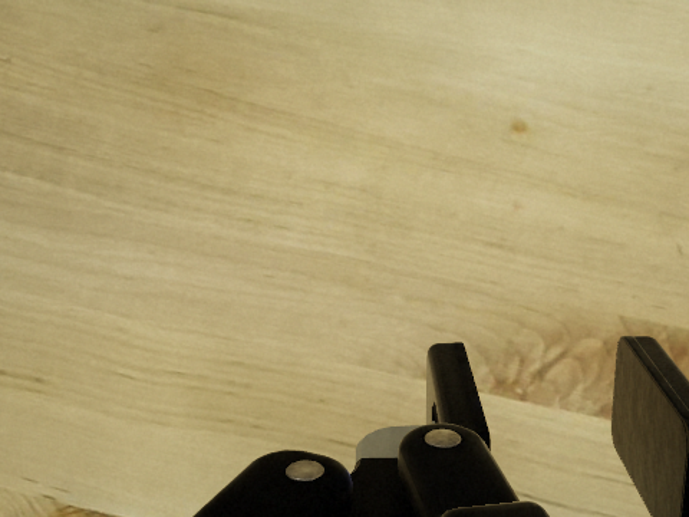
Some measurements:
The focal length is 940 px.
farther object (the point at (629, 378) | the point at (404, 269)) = point at (404, 269)
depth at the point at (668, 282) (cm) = 36.7
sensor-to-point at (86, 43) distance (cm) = 38.4
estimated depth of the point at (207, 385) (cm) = 38.9
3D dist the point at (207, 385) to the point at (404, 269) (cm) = 9.5
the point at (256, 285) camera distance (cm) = 38.4
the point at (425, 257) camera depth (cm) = 37.6
